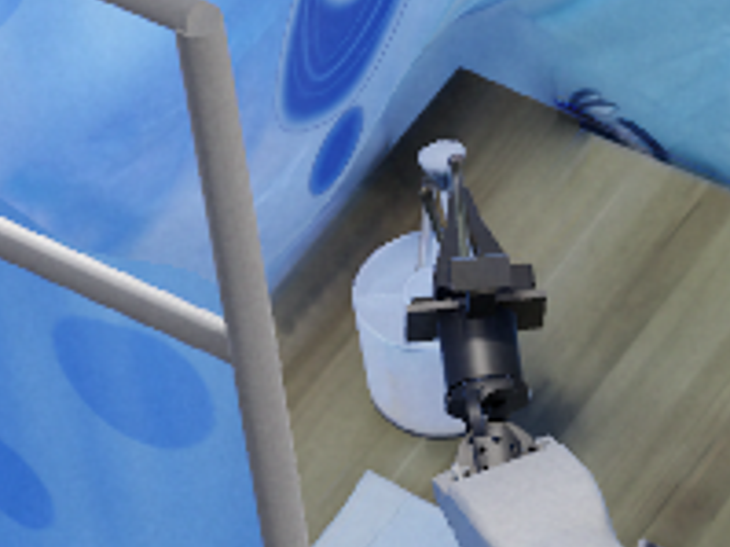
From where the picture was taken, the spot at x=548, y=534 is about 3.16 m away.
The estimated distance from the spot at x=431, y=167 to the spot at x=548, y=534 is 0.42 m.
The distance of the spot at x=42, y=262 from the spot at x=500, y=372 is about 1.18 m.
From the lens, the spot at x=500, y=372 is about 3.32 m away.
